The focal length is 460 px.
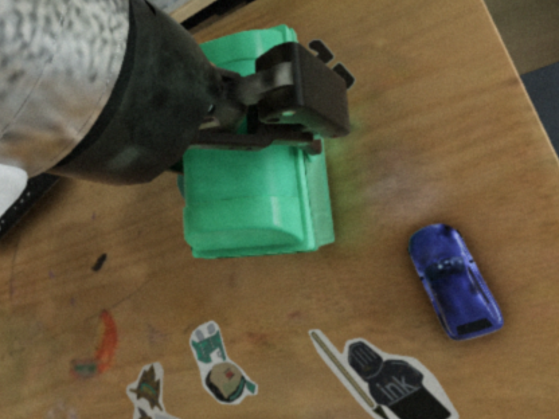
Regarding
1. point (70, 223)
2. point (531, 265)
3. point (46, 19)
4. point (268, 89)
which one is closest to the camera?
point (46, 19)

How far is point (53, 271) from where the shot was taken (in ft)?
1.401

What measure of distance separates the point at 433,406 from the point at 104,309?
0.268m

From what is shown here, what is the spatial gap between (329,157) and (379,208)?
50 mm

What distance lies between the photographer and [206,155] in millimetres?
257

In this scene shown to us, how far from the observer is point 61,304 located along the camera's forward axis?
16.55 inches

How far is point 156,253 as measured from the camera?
38.5 cm

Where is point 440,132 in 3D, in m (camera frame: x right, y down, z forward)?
(0.102, -0.051, 0.311)

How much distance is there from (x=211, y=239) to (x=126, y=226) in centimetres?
16.3

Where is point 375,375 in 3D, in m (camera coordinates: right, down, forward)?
(0.060, 0.106, 0.317)

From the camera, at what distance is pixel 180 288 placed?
1.226ft

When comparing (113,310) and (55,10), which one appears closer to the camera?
(55,10)

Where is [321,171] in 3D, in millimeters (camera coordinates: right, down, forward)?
(28, -27, 324)

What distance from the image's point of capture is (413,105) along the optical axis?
1.041 feet

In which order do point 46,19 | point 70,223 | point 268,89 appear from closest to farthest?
point 46,19
point 268,89
point 70,223

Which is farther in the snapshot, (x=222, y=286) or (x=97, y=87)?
(x=222, y=286)

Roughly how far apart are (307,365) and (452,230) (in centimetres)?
13.4

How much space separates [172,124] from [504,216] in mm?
221

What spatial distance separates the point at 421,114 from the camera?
1.034 ft

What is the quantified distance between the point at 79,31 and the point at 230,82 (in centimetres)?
8.9

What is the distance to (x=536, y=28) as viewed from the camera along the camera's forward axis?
115.8 cm

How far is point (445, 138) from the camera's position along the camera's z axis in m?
0.309

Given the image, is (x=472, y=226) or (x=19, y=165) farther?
(x=472, y=226)
